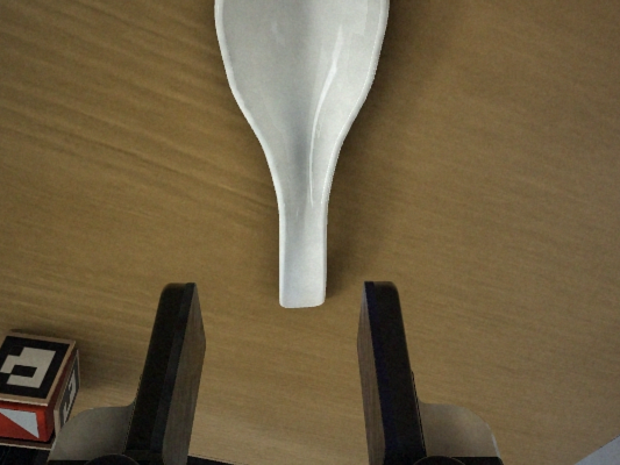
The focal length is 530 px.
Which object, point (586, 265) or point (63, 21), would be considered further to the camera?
point (586, 265)

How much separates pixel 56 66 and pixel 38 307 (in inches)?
4.12

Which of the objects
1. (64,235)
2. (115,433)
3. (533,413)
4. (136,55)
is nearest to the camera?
(115,433)

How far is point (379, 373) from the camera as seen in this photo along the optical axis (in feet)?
0.312

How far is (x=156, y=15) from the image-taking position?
13.7 cm

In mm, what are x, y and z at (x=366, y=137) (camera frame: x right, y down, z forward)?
(17, -29, 162)

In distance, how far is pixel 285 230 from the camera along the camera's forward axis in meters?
0.164

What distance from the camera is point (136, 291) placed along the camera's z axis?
203 mm

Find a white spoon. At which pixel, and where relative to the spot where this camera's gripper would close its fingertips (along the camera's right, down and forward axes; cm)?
(319, 70), offset (0.9, -6.2, 2.3)

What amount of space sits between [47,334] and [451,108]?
0.180 metres

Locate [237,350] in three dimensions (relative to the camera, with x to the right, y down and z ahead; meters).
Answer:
(-0.031, 0.050, 0.227)

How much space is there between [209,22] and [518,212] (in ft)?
0.378

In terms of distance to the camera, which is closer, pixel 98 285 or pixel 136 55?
pixel 136 55

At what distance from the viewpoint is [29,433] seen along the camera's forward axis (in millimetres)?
212

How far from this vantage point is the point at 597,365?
0.236 meters

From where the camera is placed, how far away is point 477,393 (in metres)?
0.249

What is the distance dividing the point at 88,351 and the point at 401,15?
18.2cm

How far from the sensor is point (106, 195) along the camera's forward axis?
17.4 cm
